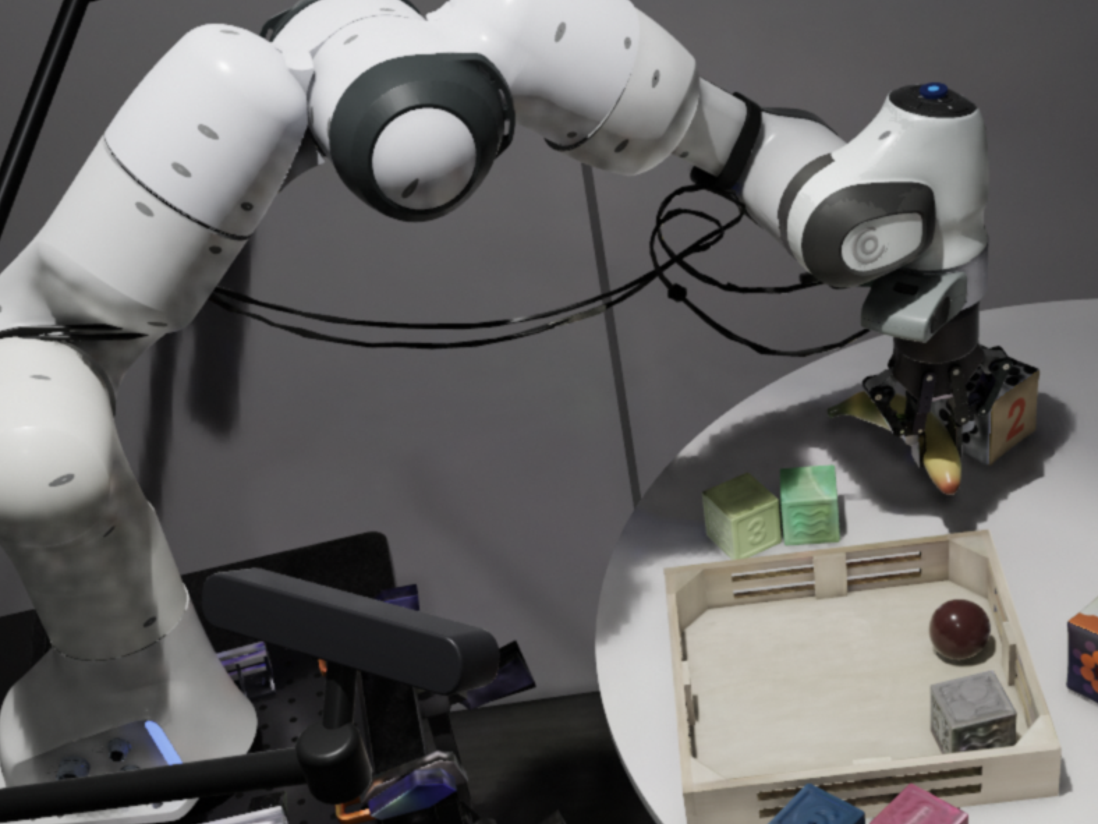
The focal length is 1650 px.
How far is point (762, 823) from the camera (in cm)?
131.0
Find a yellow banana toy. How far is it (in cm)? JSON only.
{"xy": [948, 458], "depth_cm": 149.2}
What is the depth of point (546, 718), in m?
2.480
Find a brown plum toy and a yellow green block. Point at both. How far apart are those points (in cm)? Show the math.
Brown plum toy: at (966, 628), depth ≈ 139.6 cm
Yellow green block: at (746, 522), depth ≈ 154.2 cm
Gap across the image ≈ 20.7 cm
Depth gap = 154.2 - 139.6 = 14.6 cm
Total distance = √(gap across the image² + depth gap²) = √(20.7² + 14.6²) = 25.3 cm
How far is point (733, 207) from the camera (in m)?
2.011
